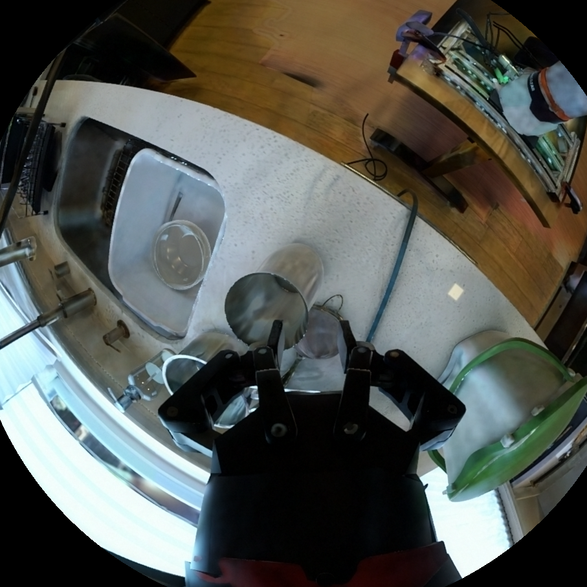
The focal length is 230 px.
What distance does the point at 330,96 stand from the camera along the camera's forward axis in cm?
92.0

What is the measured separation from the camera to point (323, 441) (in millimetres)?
74

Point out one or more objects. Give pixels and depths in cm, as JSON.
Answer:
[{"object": "tall steel cup", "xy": [292, 274], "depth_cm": 22.2}, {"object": "lidded bin", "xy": [496, 430], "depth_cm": 17.1}, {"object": "bowl", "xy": [186, 259], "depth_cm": 63.8}, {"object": "clear soap pump bottle", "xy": [142, 387], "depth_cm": 36.4}]

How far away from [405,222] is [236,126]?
29.9 cm

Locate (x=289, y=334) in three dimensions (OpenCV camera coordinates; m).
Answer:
(-0.004, 0.041, 0.228)

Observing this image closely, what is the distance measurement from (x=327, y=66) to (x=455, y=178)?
3.191 feet

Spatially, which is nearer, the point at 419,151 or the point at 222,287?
the point at 222,287

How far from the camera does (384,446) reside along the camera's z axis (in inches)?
2.70

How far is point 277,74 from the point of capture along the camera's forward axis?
2.983 feet

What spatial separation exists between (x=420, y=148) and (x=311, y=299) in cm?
122.2

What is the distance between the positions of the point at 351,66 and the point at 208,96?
2.911ft

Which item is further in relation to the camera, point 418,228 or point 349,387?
point 418,228

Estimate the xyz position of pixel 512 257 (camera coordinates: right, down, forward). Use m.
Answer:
(1.397, -0.205, 0.991)

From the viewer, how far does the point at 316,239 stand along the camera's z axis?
331mm

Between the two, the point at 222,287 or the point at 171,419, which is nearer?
the point at 171,419

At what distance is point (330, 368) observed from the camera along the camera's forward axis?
16.06 inches

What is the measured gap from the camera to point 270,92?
962 mm

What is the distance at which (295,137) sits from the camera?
1.047 metres
